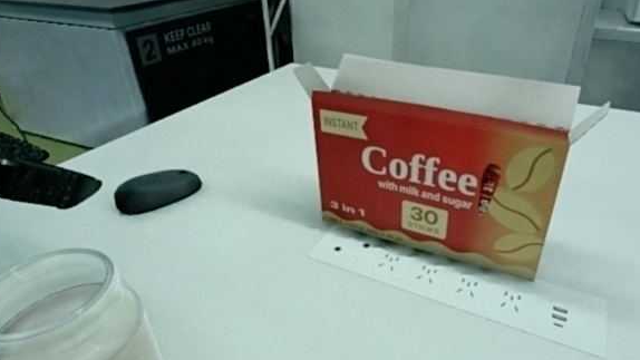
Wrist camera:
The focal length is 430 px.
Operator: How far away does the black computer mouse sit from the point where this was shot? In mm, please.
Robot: 526
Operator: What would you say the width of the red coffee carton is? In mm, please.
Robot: 243
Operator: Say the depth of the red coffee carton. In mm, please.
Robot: 412
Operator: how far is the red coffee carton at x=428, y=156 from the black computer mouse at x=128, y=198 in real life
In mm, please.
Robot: 368
